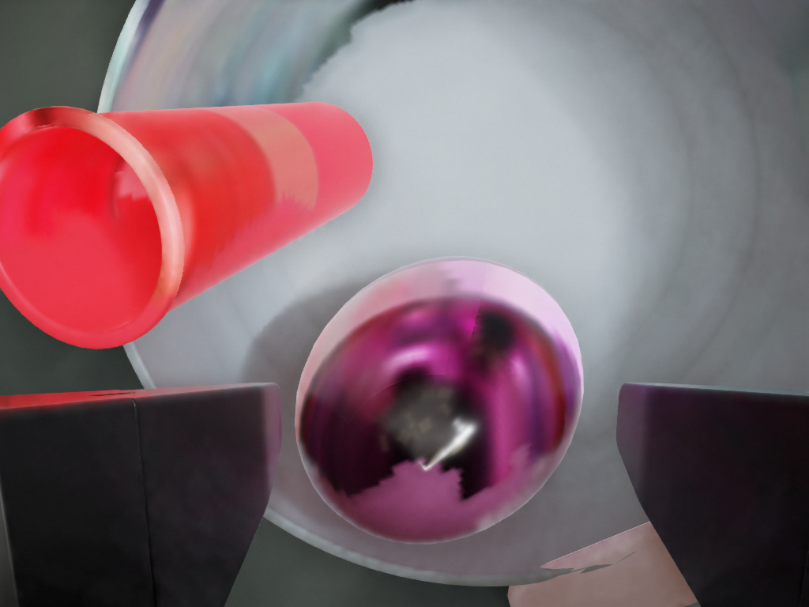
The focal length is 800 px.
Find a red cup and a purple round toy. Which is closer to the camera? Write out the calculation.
Red cup: pixel (152, 208), depth ≈ 12.6 cm
Purple round toy: pixel (461, 373), depth ≈ 10.2 cm
Depths: 10.2 < 12.6
Answer: purple round toy
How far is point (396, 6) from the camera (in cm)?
15.9
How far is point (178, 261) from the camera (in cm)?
9.1
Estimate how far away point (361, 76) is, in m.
0.16
